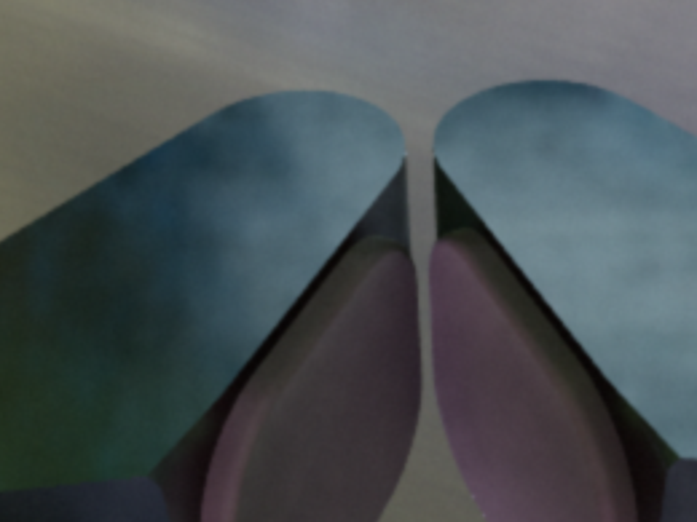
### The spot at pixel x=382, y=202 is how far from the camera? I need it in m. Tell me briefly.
Looks like 0.095 m.

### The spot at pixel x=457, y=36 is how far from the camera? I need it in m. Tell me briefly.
Looks like 0.285 m.

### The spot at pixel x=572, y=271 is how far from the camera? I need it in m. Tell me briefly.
Looks like 0.085 m.

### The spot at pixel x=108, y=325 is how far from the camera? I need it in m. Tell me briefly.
Looks like 0.085 m.

